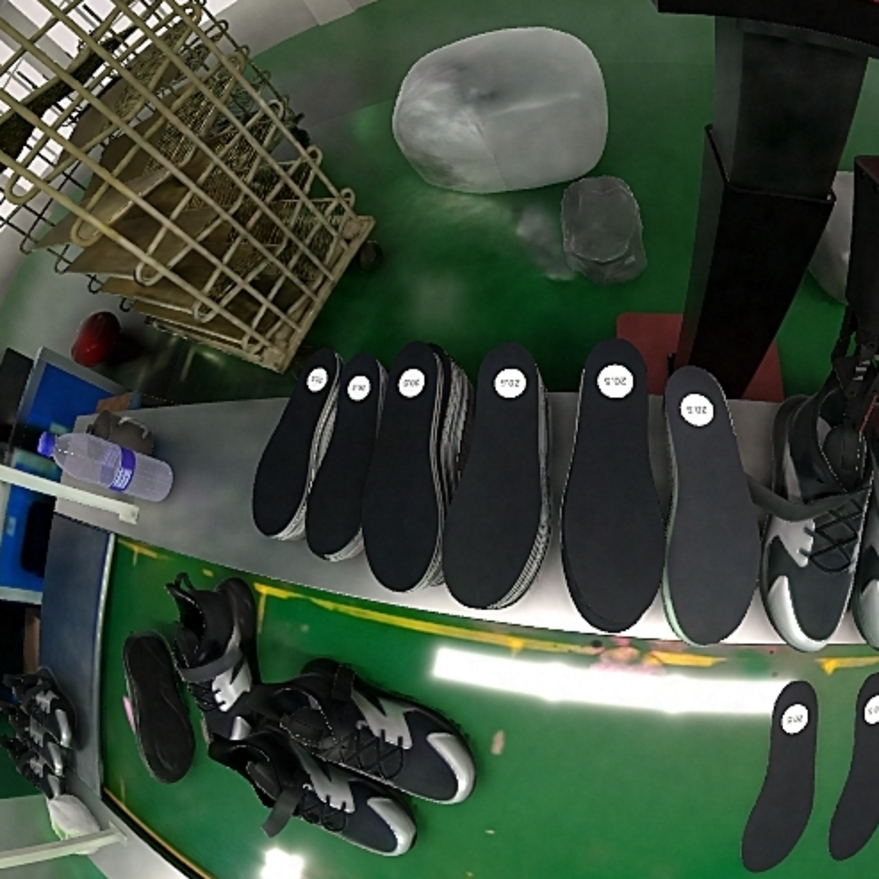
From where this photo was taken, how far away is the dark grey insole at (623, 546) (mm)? 319
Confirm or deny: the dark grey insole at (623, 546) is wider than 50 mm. yes
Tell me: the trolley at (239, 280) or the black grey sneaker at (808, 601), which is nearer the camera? black grey sneaker
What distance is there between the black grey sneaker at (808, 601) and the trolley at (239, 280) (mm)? 1344
